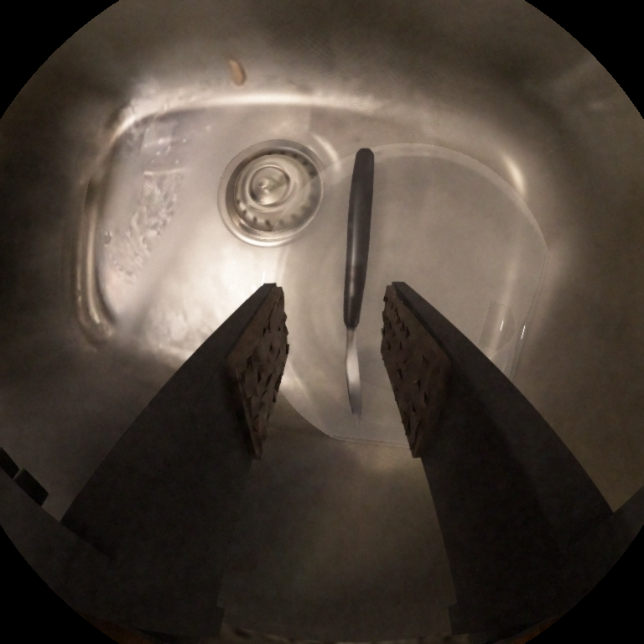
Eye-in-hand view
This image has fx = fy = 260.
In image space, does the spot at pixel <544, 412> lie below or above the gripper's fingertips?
The spot at pixel <544, 412> appears below the gripper's fingertips in the frame.
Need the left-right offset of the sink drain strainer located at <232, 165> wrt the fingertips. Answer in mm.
From here, 75 mm to the left.
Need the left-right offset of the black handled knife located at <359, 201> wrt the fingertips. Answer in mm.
From here, 15 mm to the right.
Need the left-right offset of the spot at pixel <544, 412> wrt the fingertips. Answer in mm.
From here, 144 mm to the right.
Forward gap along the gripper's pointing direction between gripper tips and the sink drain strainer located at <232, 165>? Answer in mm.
122 mm forward.
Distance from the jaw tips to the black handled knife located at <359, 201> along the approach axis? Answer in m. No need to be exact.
0.08 m in the pointing direction.
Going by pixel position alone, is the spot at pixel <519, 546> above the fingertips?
No.
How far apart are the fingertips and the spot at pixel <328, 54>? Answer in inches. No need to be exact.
The gap is 7 in.
